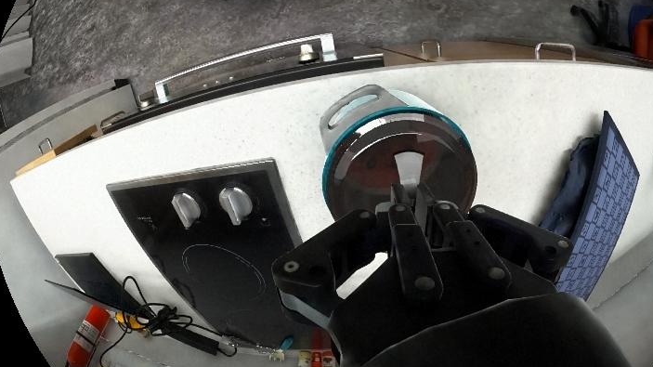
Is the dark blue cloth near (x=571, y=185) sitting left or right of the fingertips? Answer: Right.
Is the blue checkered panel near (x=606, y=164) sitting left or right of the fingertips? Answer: Right.
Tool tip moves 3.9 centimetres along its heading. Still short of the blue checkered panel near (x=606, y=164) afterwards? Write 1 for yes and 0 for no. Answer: 1
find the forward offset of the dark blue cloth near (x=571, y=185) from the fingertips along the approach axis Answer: About 0.079 metres.
